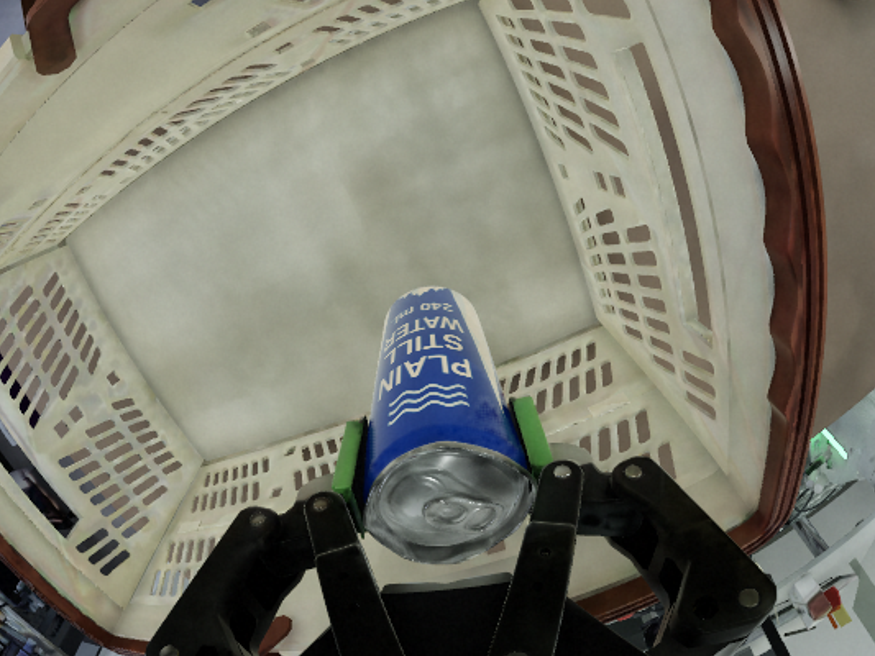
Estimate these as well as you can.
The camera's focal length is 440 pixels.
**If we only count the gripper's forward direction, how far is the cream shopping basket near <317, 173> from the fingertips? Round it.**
around 14 cm

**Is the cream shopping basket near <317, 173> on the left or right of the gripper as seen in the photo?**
left

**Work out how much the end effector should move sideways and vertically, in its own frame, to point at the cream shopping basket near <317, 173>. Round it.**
left 7 cm, up 8 cm

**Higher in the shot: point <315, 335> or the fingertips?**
point <315, 335>

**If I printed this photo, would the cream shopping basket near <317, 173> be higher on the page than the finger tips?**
yes

